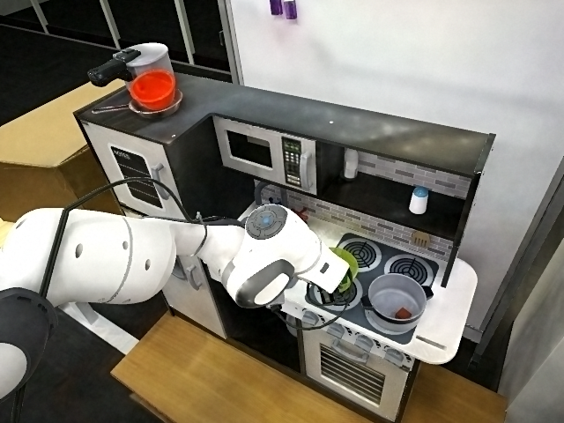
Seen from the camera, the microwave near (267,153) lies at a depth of 93.8 centimetres.
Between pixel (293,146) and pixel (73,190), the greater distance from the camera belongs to pixel (73,190).
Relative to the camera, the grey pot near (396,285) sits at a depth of 94.8 centimetres.
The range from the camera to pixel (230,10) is 123.5 centimetres.
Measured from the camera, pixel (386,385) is 102.9 centimetres away.
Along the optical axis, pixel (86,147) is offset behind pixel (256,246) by 62.9 centimetres.
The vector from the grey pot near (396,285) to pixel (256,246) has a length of 46.2 centimetres.
